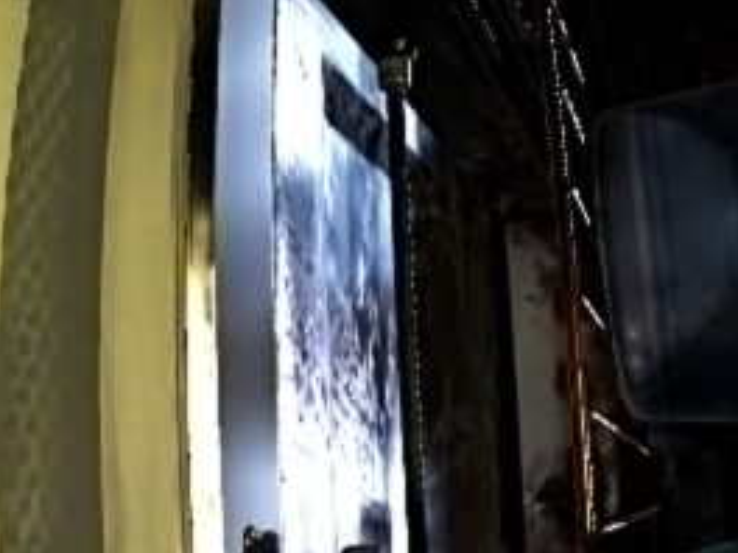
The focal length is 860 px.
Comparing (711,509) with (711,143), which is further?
(711,509)

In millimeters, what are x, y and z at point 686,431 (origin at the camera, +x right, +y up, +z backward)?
(111, -53, -282)

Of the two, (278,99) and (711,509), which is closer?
(278,99)

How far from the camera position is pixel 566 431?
43.7cm

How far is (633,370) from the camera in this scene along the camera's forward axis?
224 mm

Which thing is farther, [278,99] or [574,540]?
[574,540]

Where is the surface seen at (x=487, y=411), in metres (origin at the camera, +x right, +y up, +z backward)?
(0.057, -0.065, -0.408)

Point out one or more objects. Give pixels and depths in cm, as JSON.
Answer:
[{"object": "blue-grey container", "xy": [700, 367], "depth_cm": 21.5}]

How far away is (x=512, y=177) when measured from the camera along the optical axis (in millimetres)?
409

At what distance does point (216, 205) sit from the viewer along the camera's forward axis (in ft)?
0.586

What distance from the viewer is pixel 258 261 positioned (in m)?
0.192

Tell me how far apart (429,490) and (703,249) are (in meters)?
0.150

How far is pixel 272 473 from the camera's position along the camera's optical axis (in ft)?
0.600

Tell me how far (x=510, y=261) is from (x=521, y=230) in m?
0.019

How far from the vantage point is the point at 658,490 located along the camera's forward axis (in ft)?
1.370

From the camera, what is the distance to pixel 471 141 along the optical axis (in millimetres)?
368

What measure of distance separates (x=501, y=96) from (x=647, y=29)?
0.071m

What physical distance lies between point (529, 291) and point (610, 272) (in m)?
0.245
